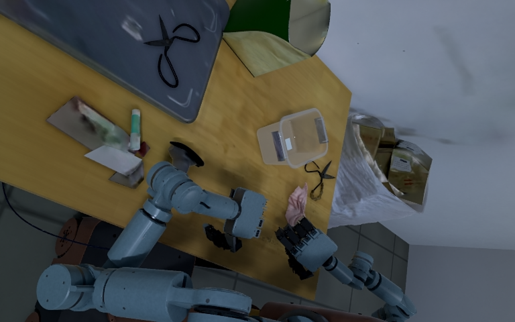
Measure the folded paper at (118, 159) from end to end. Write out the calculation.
True span: about 11.0 cm
Edges: (95, 149), (136, 168)
Apparent span = sqrt((136 - 95)^2 + (168 - 149)^2) = 45 px
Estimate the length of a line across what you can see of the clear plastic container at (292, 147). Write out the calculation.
True span: about 16.9 cm
Edges: (286, 115), (300, 166)
Apparent span = sqrt((300 - 286)^2 + (166 - 115)^2) = 53 px
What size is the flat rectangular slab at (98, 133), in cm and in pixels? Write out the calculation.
True span: about 18.3 cm
Edges: (60, 107), (128, 153)
Apparent span = sqrt((128 - 60)^2 + (153 - 107)^2) = 82 px
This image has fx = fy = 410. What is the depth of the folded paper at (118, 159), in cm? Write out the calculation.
Depth = focal length * true span / apparent span = 410 * 11.0 / 45 = 100.2 cm
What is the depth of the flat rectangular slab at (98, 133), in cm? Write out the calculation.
Depth = focal length * true span / apparent span = 410 * 18.3 / 82 = 91.5 cm
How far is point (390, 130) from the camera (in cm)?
190.4
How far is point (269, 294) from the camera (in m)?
2.40
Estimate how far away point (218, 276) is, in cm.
213.4
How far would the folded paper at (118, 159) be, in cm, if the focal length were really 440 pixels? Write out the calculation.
Depth = focal length * true span / apparent span = 440 * 11.0 / 45 = 107.6 cm
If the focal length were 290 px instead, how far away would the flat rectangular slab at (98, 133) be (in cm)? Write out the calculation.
Depth = focal length * true span / apparent span = 290 * 18.3 / 82 = 64.7 cm
